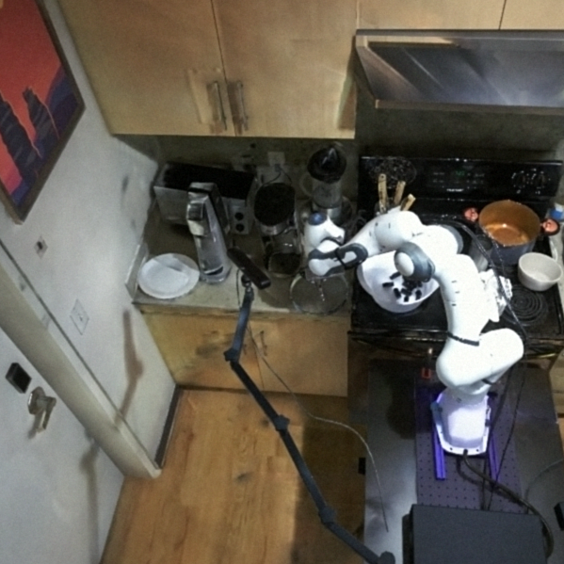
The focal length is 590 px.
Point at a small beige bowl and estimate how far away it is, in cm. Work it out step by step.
Pixel: (542, 273)
Edge pixels: (517, 271), (562, 271)
Apparent size = 562 − 517 = 45 px
Actual size ≈ 16.2 cm
Distance = focal length × actual size ÷ apparent size = 590 × 16.2 ÷ 45 = 212.4 cm
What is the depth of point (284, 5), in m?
1.617
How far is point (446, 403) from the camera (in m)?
1.810
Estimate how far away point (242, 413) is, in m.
2.909
